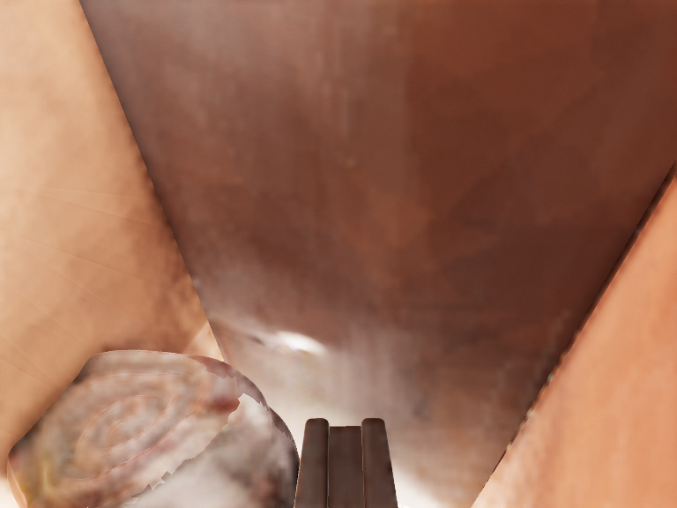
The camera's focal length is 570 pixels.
**What's the 3D distance the point at x=107, y=488 to the point at x=80, y=466? Tell me briefly.**
I get 0.7 centimeters.

**What's the camera depth reading for the point at x=311, y=501? Tell me briefly.**
8.9 centimeters.

**For this image, determine the depth of the point at x=348, y=9. Tell me briefly.**
That's 6.5 centimeters.

**I need to know which of the point at x=233, y=149 and the point at x=307, y=24 is farther from the camera. Tell me briefly.**
I think the point at x=233, y=149.

**I need to know which is nearer the camera, the point at x=107, y=488 or the point at x=586, y=97. Tell me briefly.**
The point at x=586, y=97, I think.

**Can you tell if the point at x=80, y=466 is more than 20 centimeters away from the camera?**
No.

**Can you measure the point at x=307, y=24 to the point at x=311, y=501? Tell me briefly.**
Roughly 6.9 centimeters in a straight line.

**Give an estimate of the distance between the point at x=348, y=9 and the point at x=233, y=149. Tell me briefly.**
That's roughly 3.4 centimeters.

